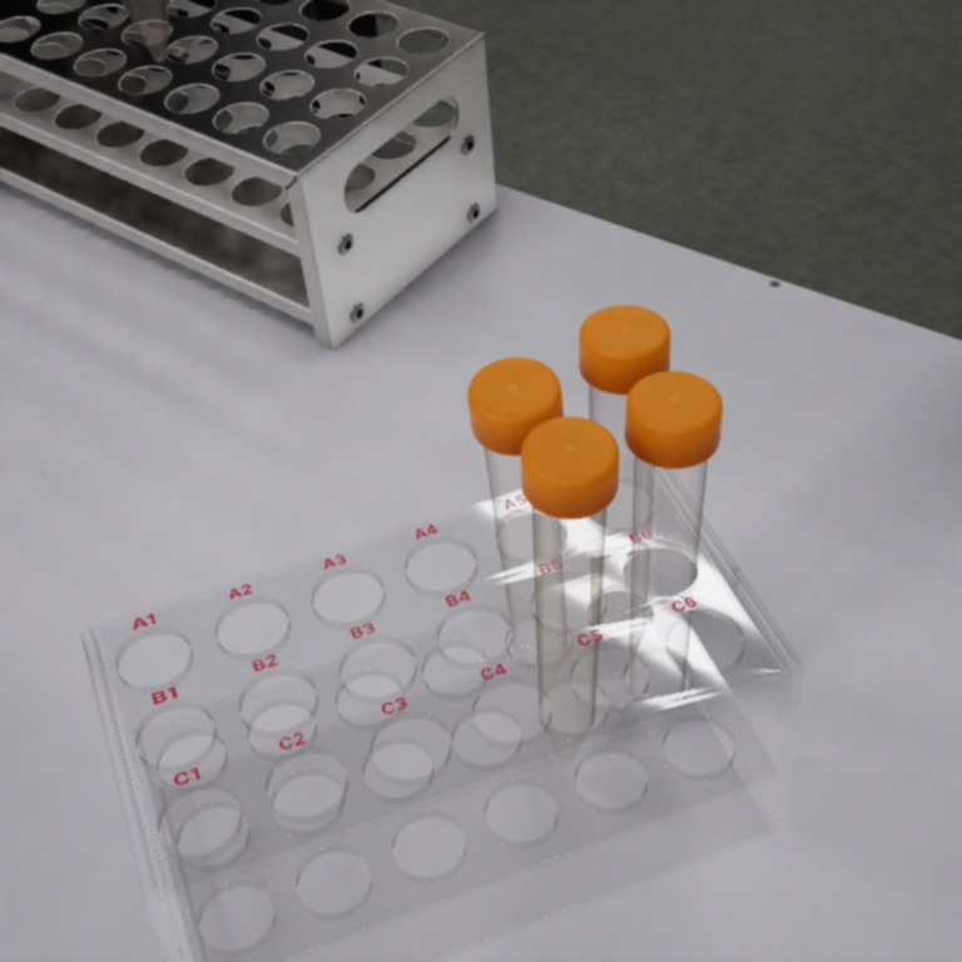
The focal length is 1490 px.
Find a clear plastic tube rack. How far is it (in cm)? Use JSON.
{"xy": [603, 799], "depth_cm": 39.4}
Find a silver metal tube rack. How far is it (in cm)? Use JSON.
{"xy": [253, 216], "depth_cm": 51.7}
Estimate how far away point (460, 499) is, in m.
0.480
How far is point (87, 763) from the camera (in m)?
0.419
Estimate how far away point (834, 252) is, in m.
1.601
